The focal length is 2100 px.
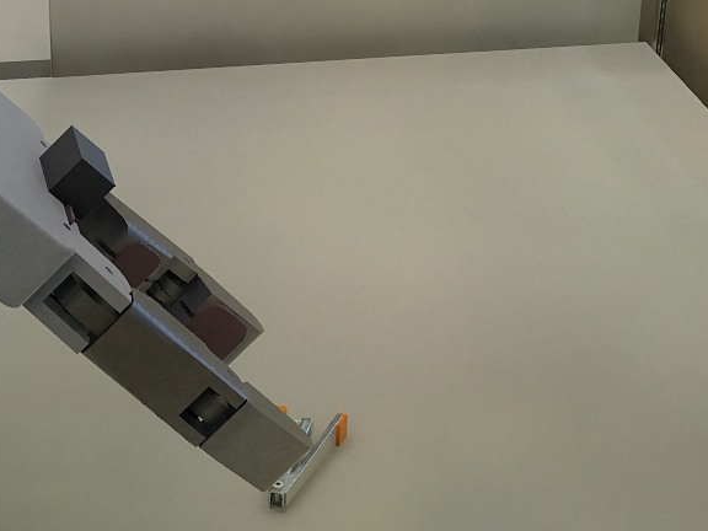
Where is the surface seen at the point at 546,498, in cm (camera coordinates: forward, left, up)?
(131.6, -12.1, -14.6)

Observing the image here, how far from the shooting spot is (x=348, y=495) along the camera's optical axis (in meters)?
1.311

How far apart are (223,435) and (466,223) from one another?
67.0 cm

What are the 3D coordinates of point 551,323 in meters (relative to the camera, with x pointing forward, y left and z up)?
(1.511, -0.142, -0.042)

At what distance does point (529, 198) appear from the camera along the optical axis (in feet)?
5.543

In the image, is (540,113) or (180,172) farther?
(540,113)

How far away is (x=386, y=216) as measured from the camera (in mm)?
1652

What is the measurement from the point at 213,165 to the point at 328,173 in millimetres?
96

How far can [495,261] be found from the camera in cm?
159.3

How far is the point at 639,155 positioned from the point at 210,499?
2.030 ft

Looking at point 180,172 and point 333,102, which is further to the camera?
point 333,102

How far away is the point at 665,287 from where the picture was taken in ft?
5.136

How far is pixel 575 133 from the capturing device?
1804mm

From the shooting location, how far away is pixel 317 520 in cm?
128.7

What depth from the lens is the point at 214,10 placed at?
1881mm

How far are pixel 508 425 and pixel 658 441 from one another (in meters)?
0.099
